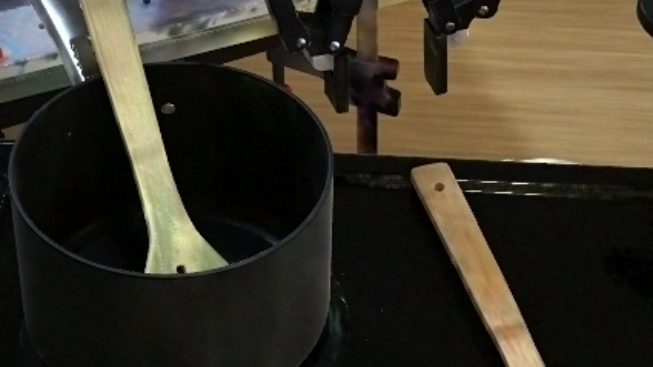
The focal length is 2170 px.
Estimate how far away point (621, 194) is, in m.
1.350
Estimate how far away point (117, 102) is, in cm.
121.6
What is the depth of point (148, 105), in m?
1.220
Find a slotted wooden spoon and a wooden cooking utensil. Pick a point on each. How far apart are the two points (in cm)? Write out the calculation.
Slotted wooden spoon: pixel (132, 122), depth ≈ 121.6 cm
Wooden cooking utensil: pixel (464, 247), depth ≈ 129.1 cm
Gap across the image ≈ 20.3 cm
Depth gap = 129.1 - 121.6 = 7.5 cm
Distance = sqrt(gap across the image^2 + depth gap^2) = sqrt(20.3^2 + 7.5^2) = 21.6 cm
